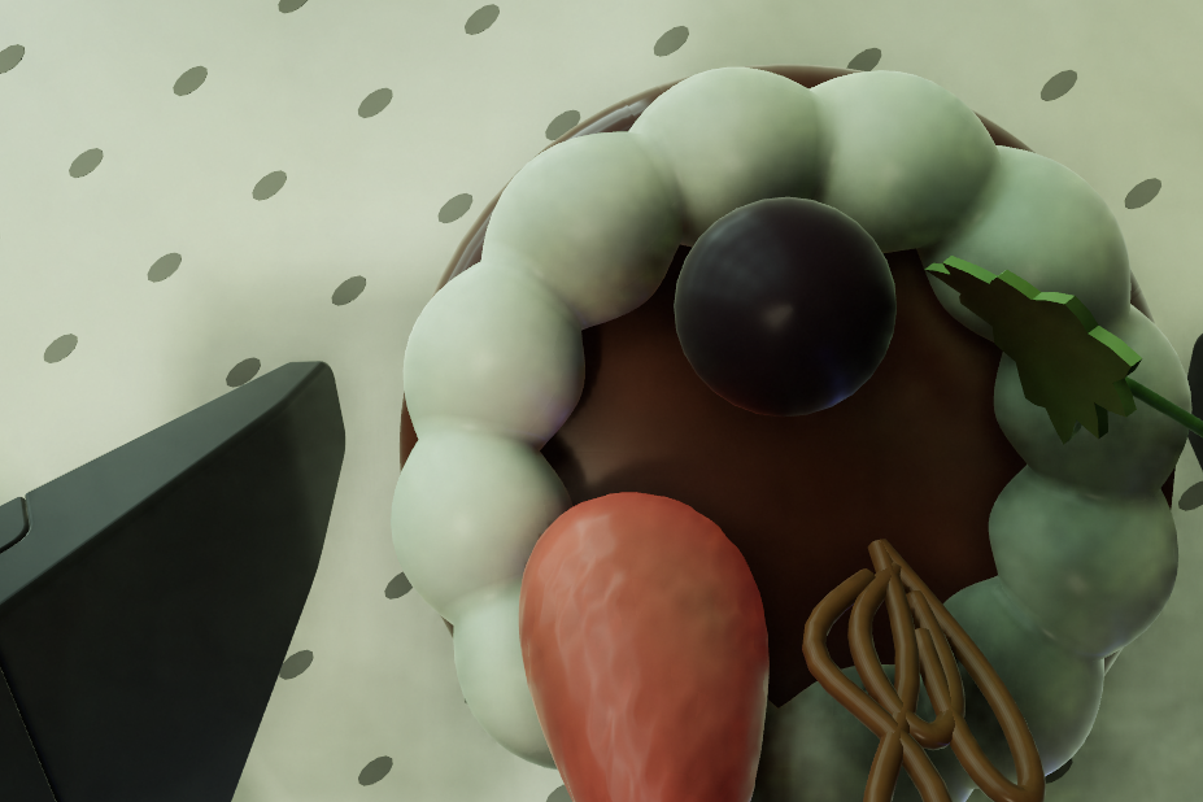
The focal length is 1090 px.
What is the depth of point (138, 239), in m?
0.14
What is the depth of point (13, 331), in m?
0.14
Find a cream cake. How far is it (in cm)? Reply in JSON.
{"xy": [684, 341], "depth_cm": 7.0}
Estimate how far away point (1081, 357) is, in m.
0.06
